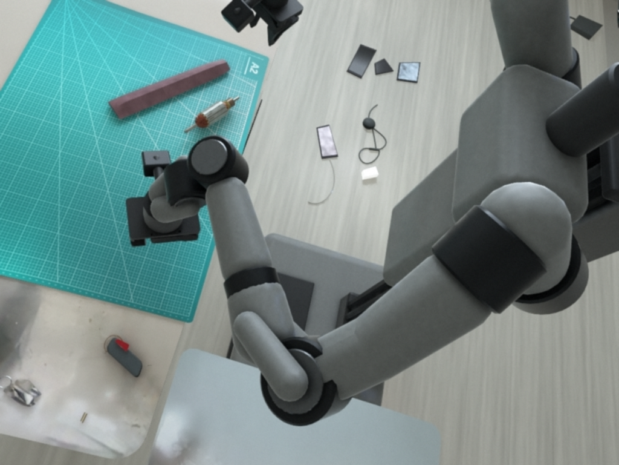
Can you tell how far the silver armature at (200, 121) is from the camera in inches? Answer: 37 in
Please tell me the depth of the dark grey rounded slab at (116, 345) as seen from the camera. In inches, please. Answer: 31 in
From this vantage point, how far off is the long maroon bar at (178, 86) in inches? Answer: 39 in
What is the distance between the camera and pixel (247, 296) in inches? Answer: 21 in
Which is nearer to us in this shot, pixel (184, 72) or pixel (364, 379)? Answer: pixel (364, 379)
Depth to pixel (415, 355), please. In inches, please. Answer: 18 in
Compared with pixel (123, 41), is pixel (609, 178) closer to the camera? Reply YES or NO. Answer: YES
